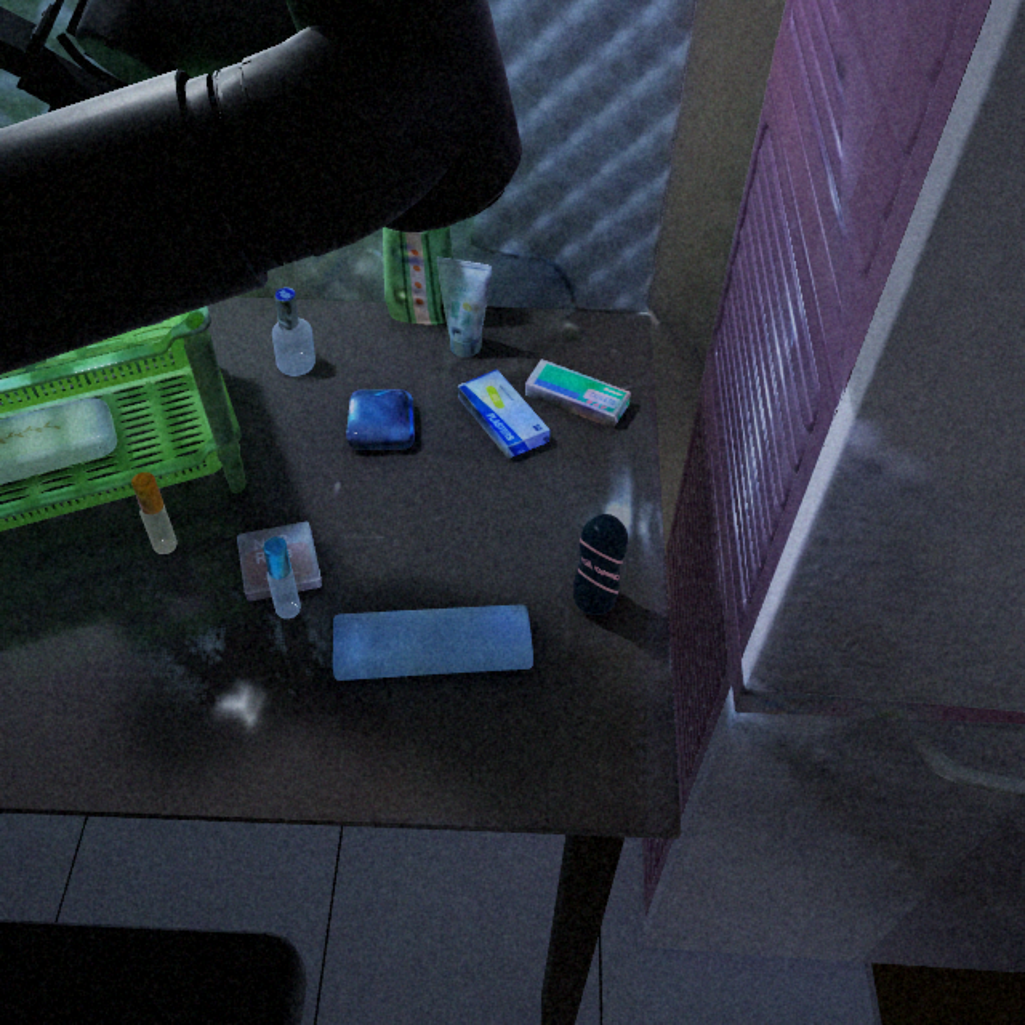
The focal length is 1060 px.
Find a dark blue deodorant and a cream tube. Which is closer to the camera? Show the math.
Dark blue deodorant: pixel (601, 585), depth: about 89.8 cm
Cream tube: pixel (463, 297), depth: about 108.3 cm
Comparison: 89.8 < 108.3
Closer: dark blue deodorant
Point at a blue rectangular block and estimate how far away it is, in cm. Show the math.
Location: (388, 635)
Opposite edges: (333, 647), (531, 636)
Span in the image = sqrt((531 - 333)^2 + (647 - 636)^2) = 198 px
Real span: about 16.7 cm
Depth = focal length * real span / span in the image = 1060 * 16.7 / 198 = 89.4 cm
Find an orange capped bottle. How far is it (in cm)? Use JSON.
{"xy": [154, 522], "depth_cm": 93.0}
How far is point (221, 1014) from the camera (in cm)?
129.1
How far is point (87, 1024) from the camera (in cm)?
128.2
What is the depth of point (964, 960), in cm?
147.1
